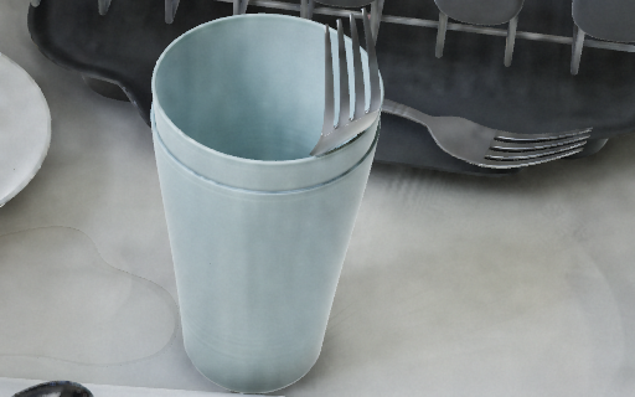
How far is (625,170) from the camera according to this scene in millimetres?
1127

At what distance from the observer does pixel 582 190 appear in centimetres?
111.5

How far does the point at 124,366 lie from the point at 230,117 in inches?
4.53

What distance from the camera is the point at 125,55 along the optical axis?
1.135 metres

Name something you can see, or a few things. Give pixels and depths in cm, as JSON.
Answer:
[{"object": "light blue cup", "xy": [227, 272], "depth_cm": 95.0}, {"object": "silver fork", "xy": [346, 124], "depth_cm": 89.6}]

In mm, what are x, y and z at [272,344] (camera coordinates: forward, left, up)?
(984, 18, -58)

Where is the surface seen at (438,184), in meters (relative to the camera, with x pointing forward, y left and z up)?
(1.112, -0.055, 0.006)

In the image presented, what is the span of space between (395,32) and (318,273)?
226mm

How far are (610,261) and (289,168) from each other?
0.230m

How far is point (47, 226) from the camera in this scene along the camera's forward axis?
1077 millimetres

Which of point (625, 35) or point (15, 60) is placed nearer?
point (625, 35)

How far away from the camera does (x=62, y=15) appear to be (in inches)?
45.16

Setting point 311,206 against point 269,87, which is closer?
point 311,206

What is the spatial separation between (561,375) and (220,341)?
0.148m

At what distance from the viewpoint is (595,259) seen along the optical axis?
42.61 inches

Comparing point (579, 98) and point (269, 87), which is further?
point (579, 98)

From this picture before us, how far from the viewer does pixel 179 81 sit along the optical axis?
96.1 cm

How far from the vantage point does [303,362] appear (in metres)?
1.007
